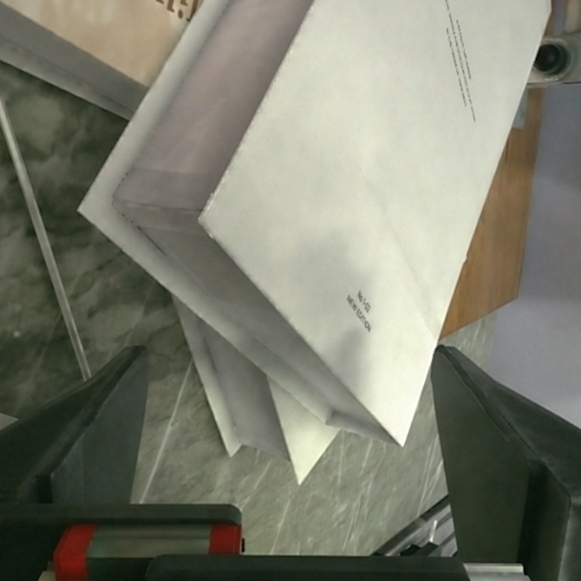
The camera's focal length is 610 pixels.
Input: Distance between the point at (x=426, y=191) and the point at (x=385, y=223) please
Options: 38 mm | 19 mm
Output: 38 mm
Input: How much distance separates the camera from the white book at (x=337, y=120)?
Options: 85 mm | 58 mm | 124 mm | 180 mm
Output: 180 mm
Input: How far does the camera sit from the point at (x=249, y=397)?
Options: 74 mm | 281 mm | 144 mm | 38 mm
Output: 281 mm
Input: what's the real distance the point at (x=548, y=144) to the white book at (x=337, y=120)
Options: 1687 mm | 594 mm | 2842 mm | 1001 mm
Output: 594 mm
